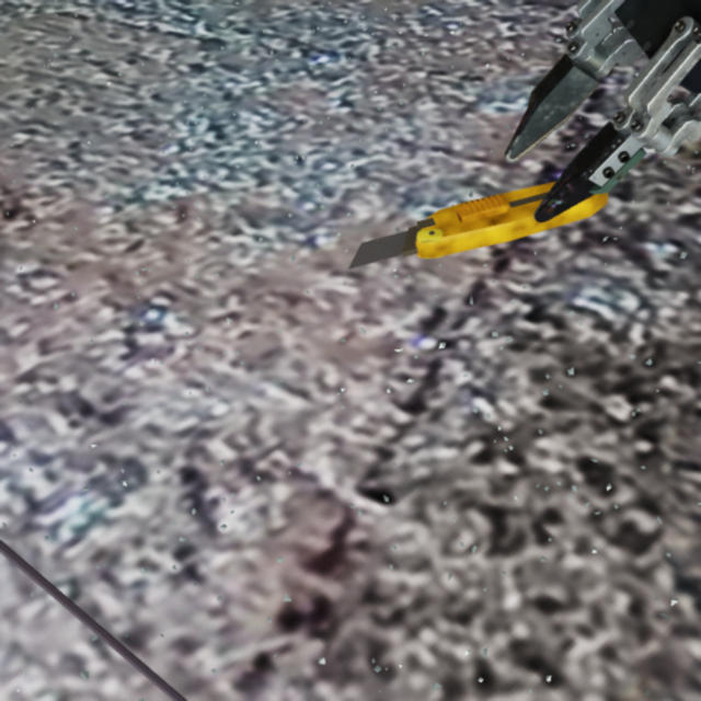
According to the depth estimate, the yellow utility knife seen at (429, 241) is 51 centimeters from the camera.
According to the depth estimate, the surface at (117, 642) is 39 centimeters from the camera.
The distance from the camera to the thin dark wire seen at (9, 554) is 43 centimeters.
